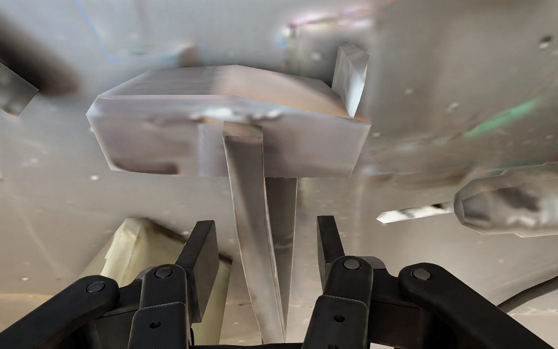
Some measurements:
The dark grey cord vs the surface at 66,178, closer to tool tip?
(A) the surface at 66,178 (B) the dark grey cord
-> (A)
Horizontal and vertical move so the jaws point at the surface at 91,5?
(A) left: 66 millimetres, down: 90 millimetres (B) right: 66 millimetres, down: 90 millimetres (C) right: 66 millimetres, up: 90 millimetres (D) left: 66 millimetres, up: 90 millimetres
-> (D)
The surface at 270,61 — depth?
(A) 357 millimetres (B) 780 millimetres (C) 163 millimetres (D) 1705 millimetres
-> (C)
